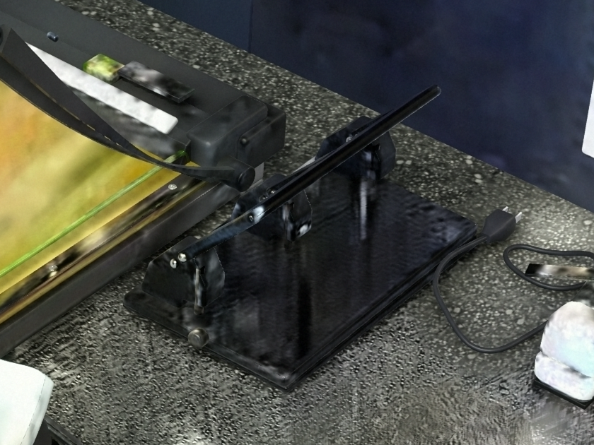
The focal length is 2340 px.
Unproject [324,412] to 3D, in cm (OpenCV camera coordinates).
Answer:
(2.0, 13.6, 167.7)

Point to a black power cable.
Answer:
[496, 230]

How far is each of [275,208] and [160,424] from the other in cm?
17.3

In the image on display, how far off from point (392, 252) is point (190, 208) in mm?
160

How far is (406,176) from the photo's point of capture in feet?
6.29

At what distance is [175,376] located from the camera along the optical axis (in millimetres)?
1700

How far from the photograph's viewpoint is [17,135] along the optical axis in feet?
6.04

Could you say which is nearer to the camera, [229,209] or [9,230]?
[9,230]

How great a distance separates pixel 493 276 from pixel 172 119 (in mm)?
278

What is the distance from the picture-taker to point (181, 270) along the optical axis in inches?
67.53

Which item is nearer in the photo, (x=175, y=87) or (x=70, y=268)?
(x=70, y=268)

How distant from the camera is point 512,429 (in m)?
1.67

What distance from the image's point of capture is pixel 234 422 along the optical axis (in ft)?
5.46

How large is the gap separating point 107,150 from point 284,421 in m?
0.29

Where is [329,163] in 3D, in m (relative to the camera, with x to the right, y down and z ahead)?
(0.024, -0.043, 1.696)

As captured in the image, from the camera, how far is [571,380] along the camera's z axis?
168.4cm

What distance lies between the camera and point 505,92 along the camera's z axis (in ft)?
6.20
